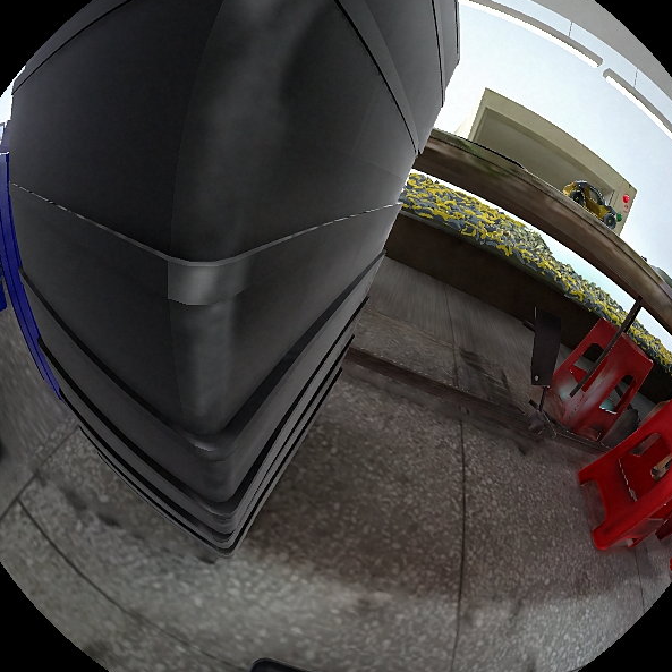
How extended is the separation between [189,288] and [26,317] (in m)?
0.614

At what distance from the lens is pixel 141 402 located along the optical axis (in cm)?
12.2

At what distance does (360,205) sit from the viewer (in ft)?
0.628

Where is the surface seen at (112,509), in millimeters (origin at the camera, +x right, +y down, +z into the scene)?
(-435, 338, 362)

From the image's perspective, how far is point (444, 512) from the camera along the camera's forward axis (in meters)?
0.576

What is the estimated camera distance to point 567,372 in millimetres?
1053

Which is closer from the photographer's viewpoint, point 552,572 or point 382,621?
point 382,621

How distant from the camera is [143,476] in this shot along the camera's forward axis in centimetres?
23.4

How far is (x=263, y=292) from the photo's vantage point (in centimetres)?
10.9

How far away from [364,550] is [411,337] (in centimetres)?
90.5

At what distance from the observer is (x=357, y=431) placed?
2.390 ft

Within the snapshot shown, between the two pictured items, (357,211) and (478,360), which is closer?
(357,211)

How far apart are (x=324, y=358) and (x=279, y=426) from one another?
117 millimetres

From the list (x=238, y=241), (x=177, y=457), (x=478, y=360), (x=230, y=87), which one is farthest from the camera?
(x=478, y=360)

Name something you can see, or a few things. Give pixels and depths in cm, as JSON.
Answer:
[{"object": "red stool", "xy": [632, 468], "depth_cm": 65.3}, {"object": "black crate", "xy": [203, 129], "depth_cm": 5.0}]

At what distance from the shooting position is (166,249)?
2.76 inches

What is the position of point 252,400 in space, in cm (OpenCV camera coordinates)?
(-4.7, 3.6, 15.2)

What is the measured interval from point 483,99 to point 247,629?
4.581 ft
